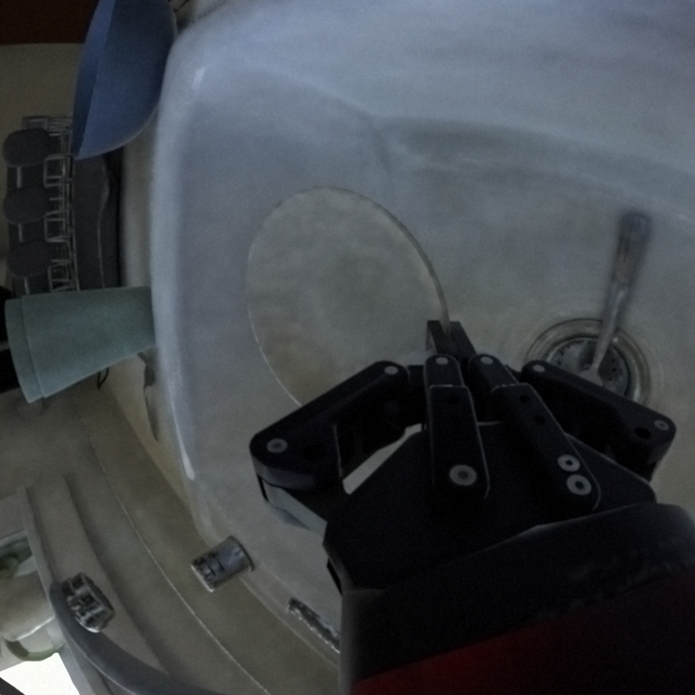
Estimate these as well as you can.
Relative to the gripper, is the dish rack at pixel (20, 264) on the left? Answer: Yes
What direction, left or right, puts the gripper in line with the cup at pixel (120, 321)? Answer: Left
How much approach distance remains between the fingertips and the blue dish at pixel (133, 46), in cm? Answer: 7.2 centimetres
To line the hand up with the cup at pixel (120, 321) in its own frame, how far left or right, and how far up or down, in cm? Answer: Left 24.5 centimetres and down 2.3 centimetres
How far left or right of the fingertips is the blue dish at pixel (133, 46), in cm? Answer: Left 19.7 centimetres
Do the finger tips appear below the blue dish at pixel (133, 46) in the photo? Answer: Yes
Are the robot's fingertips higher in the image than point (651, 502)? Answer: Yes
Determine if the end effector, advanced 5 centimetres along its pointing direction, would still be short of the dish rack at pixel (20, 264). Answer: Yes
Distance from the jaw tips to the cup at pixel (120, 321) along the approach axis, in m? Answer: 0.084 metres
